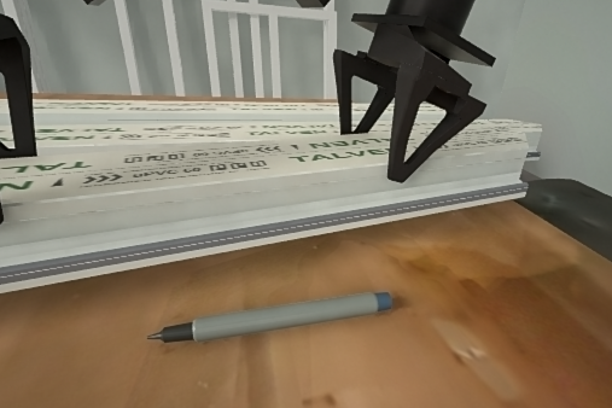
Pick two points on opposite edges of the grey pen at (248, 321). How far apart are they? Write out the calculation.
Physical span: about 13.2 cm
Edge pixels: (147, 338), (390, 299)
Apparent span = sqrt((390 - 147)^2 + (338 - 299)^2) = 246 px
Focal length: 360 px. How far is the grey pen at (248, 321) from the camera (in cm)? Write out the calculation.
Distance from the camera = focal length * physical span / apparent span = 360 * 13.2 / 246 = 19.3 cm
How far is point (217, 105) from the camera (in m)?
0.53
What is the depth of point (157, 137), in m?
0.38
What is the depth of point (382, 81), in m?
0.32
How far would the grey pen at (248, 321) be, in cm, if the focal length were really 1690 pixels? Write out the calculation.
Distance from the camera = focal length * physical span / apparent span = 1690 * 13.2 / 246 = 90.7 cm
